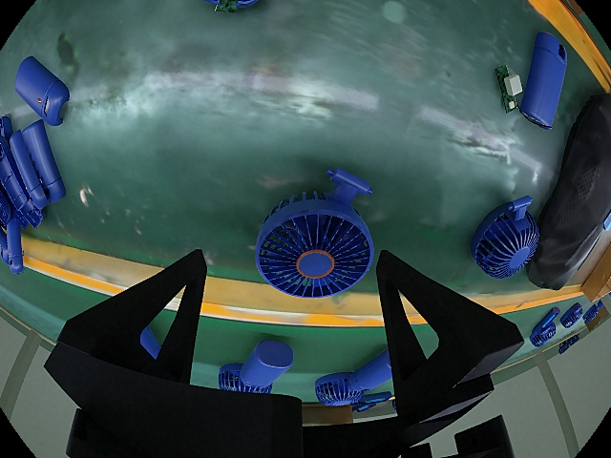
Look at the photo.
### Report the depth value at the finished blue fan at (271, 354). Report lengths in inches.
Close to 9.2 inches.

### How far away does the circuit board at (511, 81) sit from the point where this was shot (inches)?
About 4.5 inches from the camera.

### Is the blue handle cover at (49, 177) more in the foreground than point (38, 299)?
Yes.

